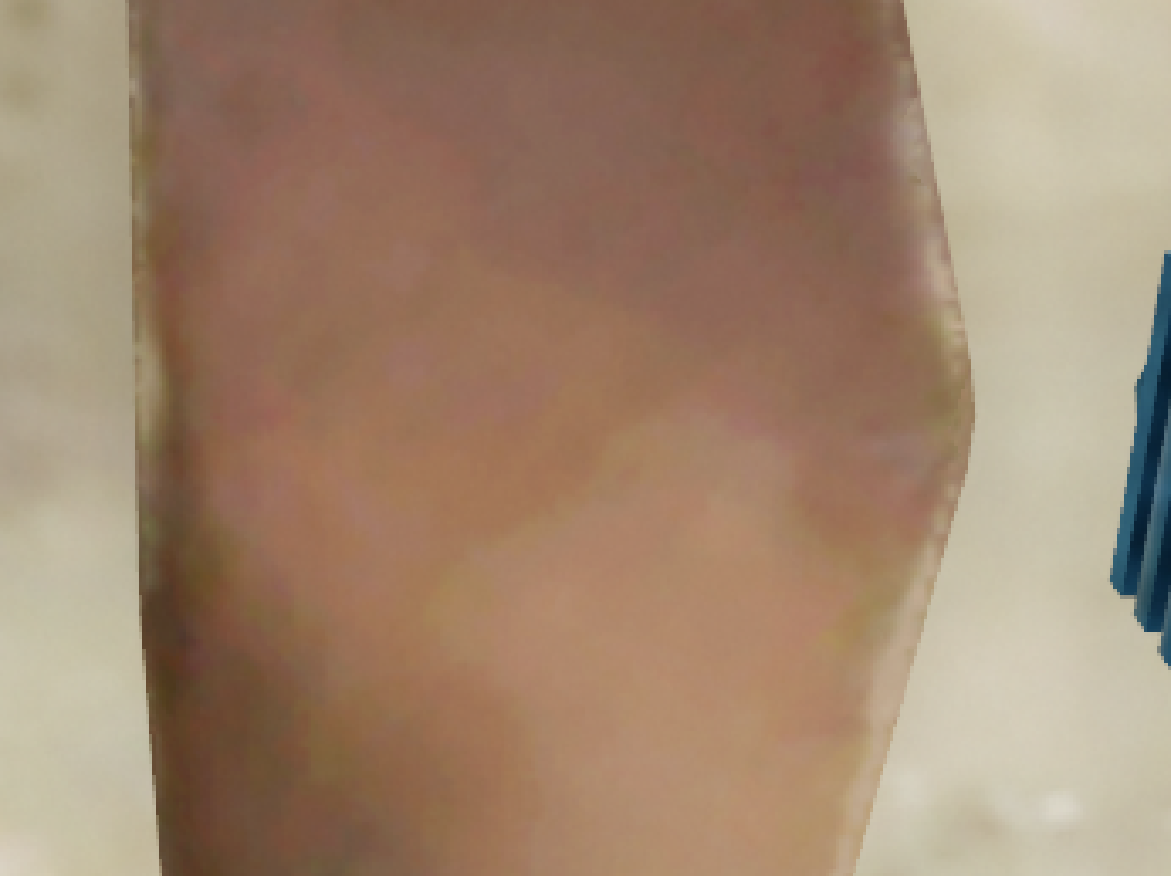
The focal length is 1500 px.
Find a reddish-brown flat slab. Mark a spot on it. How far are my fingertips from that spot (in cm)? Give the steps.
Where the fingertips would meet: pixel (558, 407), depth ≈ 8.5 cm
Reddish-brown flat slab: pixel (411, 52), depth ≈ 9.2 cm
Forward = object depth − fingertip depth = 9.2 − 8.5 = 0.7 cm
Right of the fingertips ≈ -0.9 cm
Down from the fingertips ≈ -2.2 cm
Straight-line distance = √(forward² + right² + down²) = √(0.7² + (-0.9)² + (-2.2)²) = 2.5 cm
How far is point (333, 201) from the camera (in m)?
0.093
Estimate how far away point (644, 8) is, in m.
0.091
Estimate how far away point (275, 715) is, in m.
0.097
